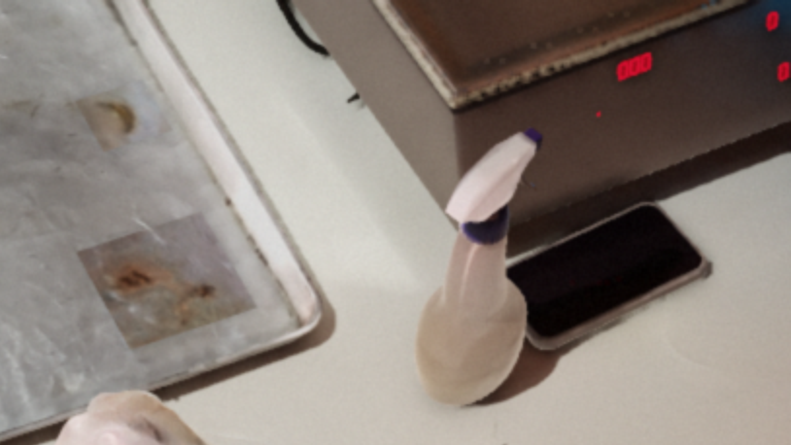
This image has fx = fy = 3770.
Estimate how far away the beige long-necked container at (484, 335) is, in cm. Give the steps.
Real size ≈ 7.3 cm
Edge pixels: (421, 309), (524, 330)
Size in the image = √((524 − 421)² + (330 − 309)²) = 105 px
Distance = focal length × real size / size in the image = 3770 × 7.3 / 105 = 262.1 cm
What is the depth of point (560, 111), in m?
2.68
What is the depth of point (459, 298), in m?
2.59
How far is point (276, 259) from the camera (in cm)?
272.7
